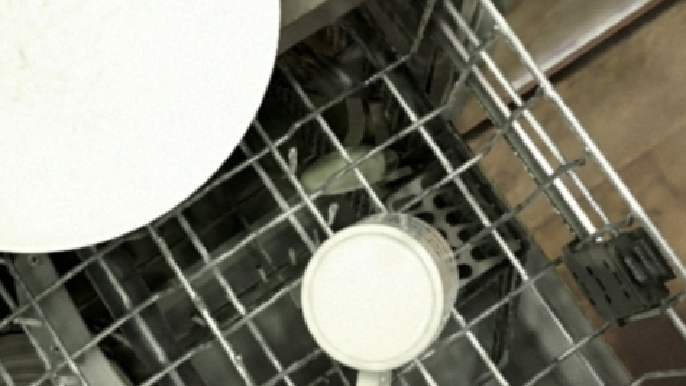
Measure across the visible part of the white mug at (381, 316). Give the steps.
True size ≈ 8.2 cm
Endpoints: (306, 264), (426, 348)
Apparent size = sqrt((426 - 306)^2 + (348 - 264)^2) = 146 px
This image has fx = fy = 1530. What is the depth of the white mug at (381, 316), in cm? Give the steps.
Depth = focal length * true size / apparent size = 1530 * 8.2 / 146 = 85.9 cm
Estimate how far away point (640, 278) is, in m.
0.811
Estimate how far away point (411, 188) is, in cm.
117.6
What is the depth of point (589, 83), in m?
1.610
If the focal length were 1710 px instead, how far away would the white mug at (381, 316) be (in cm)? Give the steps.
Depth = focal length * true size / apparent size = 1710 * 8.2 / 146 = 96.0 cm
